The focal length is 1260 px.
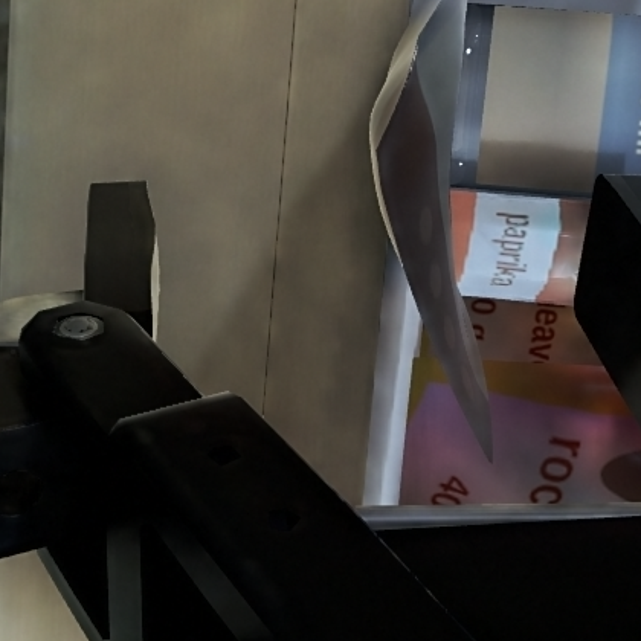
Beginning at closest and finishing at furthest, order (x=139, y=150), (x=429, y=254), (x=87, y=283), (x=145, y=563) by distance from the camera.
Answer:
1. (x=145, y=563)
2. (x=87, y=283)
3. (x=429, y=254)
4. (x=139, y=150)

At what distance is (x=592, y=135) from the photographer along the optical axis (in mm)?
362

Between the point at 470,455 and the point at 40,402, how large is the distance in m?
0.266

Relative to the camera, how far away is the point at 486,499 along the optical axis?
0.374 m

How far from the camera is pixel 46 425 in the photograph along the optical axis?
0.118 metres

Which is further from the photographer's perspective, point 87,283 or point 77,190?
point 77,190

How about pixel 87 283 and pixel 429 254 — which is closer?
pixel 87 283

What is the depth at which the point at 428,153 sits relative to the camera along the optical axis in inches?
6.96

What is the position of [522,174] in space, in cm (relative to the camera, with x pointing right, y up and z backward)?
(5.8, 4.2, -36.8)

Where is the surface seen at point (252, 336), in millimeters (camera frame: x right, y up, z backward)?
(-11, -3, -212)

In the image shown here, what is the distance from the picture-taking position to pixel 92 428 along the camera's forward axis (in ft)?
0.351

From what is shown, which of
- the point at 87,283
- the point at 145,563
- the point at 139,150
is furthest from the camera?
the point at 139,150

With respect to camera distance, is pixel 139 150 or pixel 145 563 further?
pixel 139 150

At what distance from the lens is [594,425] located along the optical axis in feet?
1.208

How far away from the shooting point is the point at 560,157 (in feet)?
1.195

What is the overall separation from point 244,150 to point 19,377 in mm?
92

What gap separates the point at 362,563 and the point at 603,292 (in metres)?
0.089

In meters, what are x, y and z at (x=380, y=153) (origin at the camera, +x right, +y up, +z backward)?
(0.007, 0.021, -0.159)

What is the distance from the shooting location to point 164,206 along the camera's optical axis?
0.210 metres

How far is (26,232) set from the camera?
8.44 inches

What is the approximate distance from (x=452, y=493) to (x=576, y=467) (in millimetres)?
38

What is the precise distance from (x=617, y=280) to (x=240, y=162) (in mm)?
71
